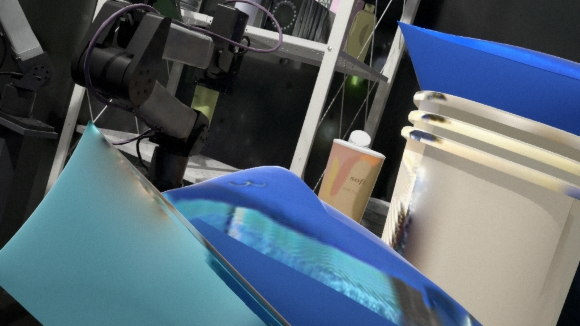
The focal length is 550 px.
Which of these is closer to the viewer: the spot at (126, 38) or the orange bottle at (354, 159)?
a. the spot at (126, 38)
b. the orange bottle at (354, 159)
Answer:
a. the spot at (126, 38)
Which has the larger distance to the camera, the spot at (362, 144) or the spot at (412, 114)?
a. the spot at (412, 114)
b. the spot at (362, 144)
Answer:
b. the spot at (362, 144)
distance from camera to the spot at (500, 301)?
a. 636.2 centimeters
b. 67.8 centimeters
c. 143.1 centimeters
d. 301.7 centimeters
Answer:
b. 67.8 centimeters
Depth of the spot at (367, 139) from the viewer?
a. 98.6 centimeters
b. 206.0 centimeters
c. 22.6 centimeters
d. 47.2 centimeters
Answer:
a. 98.6 centimeters
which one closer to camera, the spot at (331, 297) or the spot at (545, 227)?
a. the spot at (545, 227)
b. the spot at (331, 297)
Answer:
b. the spot at (331, 297)
